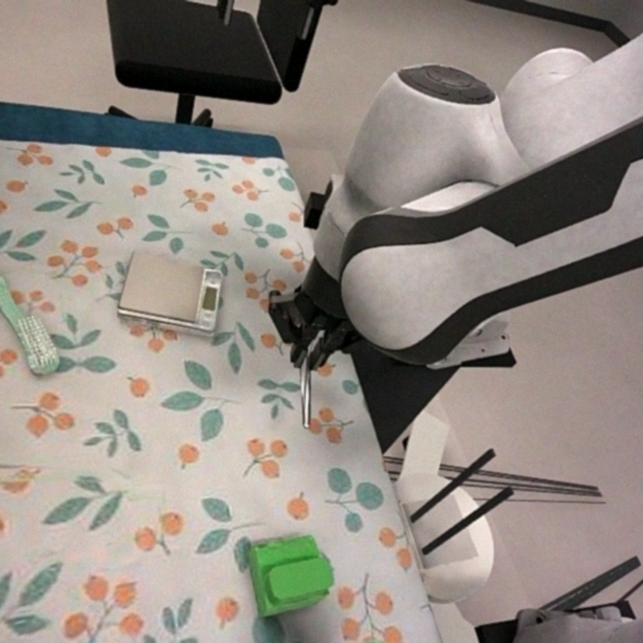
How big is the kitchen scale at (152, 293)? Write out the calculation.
Physical size ~ 12.1 cm
Opposite edges: (123, 284), (218, 303)
Size in pixels = sqrt((218 - 123)**2 + (303 - 284)**2) = 97 px
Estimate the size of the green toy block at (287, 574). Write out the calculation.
Physical size ~ 8.0 cm
Opposite edges: (252, 582), (330, 566)
Size in pixels = sqrt((330 - 252)**2 + (582 - 566)**2) = 80 px
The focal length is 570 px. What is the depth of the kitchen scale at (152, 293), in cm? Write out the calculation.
Depth = focal length * physical size / size in pixels = 570 * 12.1 / 97 = 71.1 cm
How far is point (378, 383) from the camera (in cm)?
85.7
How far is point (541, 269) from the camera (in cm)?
27.7
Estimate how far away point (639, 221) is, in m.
0.243
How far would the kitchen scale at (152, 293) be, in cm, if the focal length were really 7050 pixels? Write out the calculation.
Depth = focal length * physical size / size in pixels = 7050 * 12.1 / 97 = 879.4 cm
